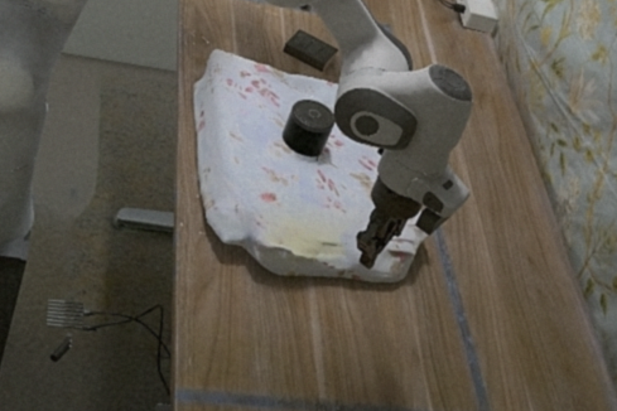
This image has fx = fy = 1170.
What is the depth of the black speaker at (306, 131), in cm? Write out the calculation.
Physical size ~ 9.8 cm
Opposite edges: (298, 153), (318, 102)
Apparent size = sqrt((318 - 298)**2 + (153 - 102)**2) = 55 px
Distance from the camera = focal length * physical size / apparent size = 1170 * 9.8 / 55 = 208.5 cm
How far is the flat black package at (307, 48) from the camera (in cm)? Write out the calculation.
Physical size ~ 9.8 cm
Opposite edges: (289, 39), (331, 61)
Apparent size = sqrt((331 - 289)**2 + (61 - 39)**2) = 47 px
Distance from the camera = focal length * physical size / apparent size = 1170 * 9.8 / 47 = 244.0 cm
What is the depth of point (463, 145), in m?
2.34
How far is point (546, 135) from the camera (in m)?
2.31
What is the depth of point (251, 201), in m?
1.89
